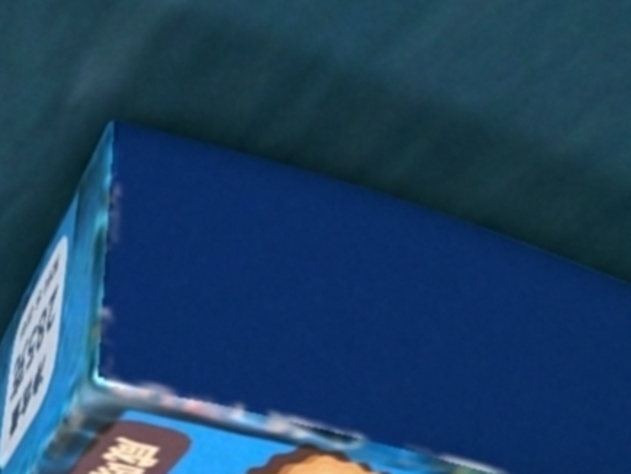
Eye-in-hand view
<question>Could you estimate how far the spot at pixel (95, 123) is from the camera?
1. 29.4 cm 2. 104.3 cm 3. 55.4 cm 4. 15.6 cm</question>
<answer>4</answer>
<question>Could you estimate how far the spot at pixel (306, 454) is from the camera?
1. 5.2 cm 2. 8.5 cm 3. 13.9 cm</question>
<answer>3</answer>
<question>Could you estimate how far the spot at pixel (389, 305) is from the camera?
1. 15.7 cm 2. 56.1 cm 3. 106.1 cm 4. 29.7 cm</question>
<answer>1</answer>
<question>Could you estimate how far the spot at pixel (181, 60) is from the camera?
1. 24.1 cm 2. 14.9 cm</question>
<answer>2</answer>
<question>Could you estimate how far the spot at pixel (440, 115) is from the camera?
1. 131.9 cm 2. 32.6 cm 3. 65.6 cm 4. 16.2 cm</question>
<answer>4</answer>
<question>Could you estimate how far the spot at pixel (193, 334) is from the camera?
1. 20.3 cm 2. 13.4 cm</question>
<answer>2</answer>
